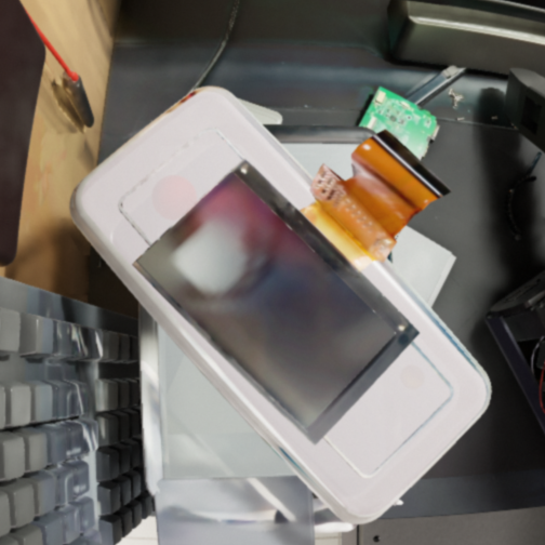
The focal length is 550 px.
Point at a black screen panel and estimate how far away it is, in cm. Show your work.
Location: (290, 305)
Opposite edges: (221, 356), (419, 159)
Apparent size = sqrt((419 - 221)^2 + (356 - 159)^2) = 279 px
Real size ≈ 10.1 cm
Distance from the camera = focal length * real size / apparent size = 550 * 10.1 / 279 = 19.9 cm
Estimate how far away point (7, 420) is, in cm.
17.3
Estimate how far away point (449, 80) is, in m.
0.444
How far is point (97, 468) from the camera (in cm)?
26.7
